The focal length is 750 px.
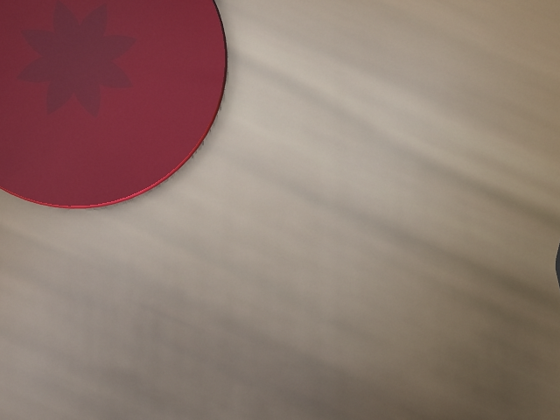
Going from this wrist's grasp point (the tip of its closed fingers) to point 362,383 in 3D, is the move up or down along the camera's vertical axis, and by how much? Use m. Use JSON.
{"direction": "down", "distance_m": 0.049}

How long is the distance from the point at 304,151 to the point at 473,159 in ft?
0.17

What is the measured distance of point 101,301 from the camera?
0.23 metres

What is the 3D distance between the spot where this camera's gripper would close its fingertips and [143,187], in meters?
0.11

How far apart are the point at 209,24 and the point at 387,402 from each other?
127 mm

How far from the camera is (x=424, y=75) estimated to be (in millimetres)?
232

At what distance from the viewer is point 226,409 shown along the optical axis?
227mm

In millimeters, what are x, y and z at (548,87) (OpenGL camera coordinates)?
(83, 38, -232)

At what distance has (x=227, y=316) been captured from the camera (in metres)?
0.23

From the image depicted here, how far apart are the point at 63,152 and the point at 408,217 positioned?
0.11 meters

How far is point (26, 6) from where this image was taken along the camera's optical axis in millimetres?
230

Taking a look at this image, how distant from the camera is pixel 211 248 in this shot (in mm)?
229

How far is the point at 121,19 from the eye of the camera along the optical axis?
0.23 meters

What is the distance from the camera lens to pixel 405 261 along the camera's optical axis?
0.23 metres

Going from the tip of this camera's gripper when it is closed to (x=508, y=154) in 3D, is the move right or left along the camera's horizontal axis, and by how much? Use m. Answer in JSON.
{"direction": "right", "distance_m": 0.072}

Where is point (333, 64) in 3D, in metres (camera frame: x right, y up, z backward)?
(0.017, 0.045, -0.232)

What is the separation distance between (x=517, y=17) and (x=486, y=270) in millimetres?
80

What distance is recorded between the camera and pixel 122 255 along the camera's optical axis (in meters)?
0.23

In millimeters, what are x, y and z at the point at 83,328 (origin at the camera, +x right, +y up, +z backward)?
(-59, -36, -228)

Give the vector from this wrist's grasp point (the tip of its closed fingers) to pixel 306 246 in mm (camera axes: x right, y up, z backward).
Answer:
(10, -7, -101)

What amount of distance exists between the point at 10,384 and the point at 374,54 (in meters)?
0.15

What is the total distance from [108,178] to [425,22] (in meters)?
0.11
